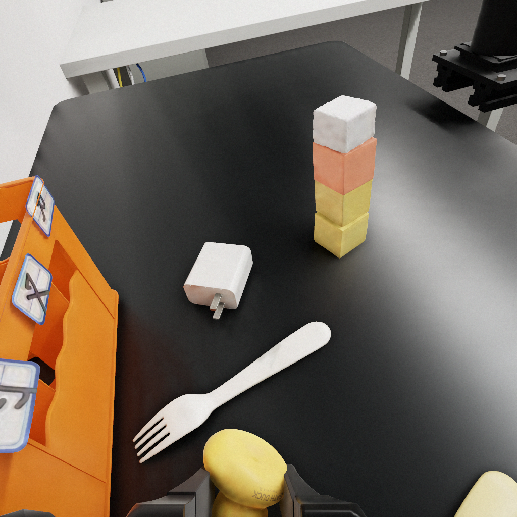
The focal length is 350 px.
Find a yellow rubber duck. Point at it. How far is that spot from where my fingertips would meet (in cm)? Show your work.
Where the fingertips would meet: pixel (250, 487), depth: about 18.5 cm
Yellow rubber duck: pixel (257, 472), depth: about 16.3 cm
Forward = object depth - fingertip depth = 16.3 - 18.5 = -2.2 cm
Right of the fingertips: about 0.4 cm
Down from the fingertips: about -2.1 cm
Distance = sqrt(forward^2 + right^2 + down^2) = sqrt((-2.2)^2 + 0.4^2 + (-2.1)^2) = 3.1 cm
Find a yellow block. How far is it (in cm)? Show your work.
Pixel: (349, 203)
Edge pixels: (315, 203), (370, 202)
Span in the image = sqrt((370 - 315)^2 + (203 - 202)^2) = 55 px
Actual span: about 4.7 cm
Distance from the camera = focal length * actual span / span in the image = 350 * 4.7 / 55 = 29.9 cm
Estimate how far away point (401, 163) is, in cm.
41.6
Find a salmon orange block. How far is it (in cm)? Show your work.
Pixel: (326, 171)
Edge pixels: (313, 169), (374, 165)
Span in the image = sqrt((374 - 313)^2 + (169 - 165)^2) = 61 px
Actual span: about 4.8 cm
Distance from the camera = focal length * actual span / span in the image = 350 * 4.8 / 61 = 27.5 cm
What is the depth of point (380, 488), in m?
0.20
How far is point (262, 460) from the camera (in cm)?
17.4
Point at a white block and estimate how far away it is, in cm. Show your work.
Pixel: (331, 128)
Edge pixels: (313, 122), (374, 126)
Span in the image = sqrt((374 - 313)^2 + (126 - 122)^2) = 61 px
Actual span: about 4.6 cm
Distance from the camera = focal length * actual span / span in the image = 350 * 4.6 / 61 = 26.4 cm
